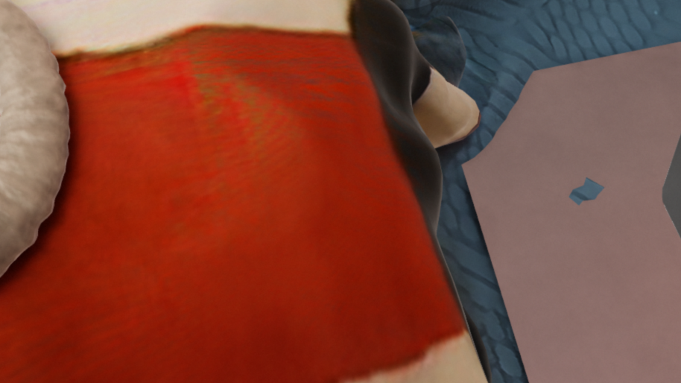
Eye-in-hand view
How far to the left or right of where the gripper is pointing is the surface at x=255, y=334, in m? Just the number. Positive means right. -0.013
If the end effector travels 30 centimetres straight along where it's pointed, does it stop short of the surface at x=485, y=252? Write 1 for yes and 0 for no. 0
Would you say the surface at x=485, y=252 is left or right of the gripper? right
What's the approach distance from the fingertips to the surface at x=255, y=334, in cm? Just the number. 2.8
